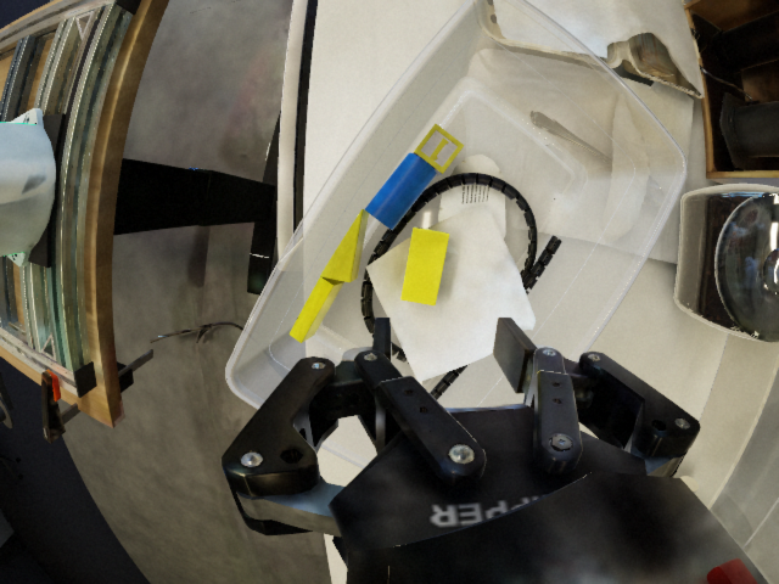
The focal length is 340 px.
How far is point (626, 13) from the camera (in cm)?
19.8
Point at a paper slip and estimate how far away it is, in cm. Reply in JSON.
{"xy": [489, 196], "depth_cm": 28.6}
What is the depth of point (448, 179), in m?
0.274
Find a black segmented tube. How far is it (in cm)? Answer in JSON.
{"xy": [504, 190], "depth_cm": 27.4}
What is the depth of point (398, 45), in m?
0.261
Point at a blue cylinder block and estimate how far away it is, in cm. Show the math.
Location: (414, 184)
Edge pixels: (378, 220), (425, 160)
Size in pixels = √((425 - 378)² + (220 - 160)²) = 76 px
Real size ≈ 6.0 cm
Depth = focal length × real size / size in pixels = 340 × 6.0 / 76 = 26.8 cm
